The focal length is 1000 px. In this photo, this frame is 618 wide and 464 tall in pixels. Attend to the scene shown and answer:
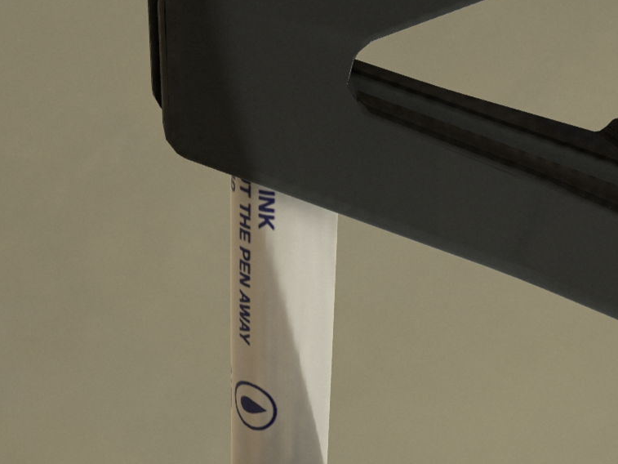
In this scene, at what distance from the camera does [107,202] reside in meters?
0.513

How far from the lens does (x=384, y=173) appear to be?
0.084 metres

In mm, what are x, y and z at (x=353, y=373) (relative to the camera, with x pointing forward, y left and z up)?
(536, -24, -76)

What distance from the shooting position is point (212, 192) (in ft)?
1.730

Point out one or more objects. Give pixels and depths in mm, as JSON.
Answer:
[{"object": "white pen barrel", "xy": [276, 446], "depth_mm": 100}]

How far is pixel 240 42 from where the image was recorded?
0.259ft

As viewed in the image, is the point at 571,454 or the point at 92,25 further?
the point at 571,454

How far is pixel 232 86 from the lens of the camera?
0.080 metres

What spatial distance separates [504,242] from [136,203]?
443 millimetres

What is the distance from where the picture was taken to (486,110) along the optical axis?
10.5cm

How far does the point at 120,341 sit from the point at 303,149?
440 millimetres

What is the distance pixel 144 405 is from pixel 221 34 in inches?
17.65

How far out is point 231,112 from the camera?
0.267ft

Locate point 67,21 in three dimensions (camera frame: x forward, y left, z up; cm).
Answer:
(51.7, 12.4, 10.8)

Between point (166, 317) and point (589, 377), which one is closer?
point (166, 317)

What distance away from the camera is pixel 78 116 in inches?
20.24

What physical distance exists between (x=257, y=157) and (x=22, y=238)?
17.36 inches
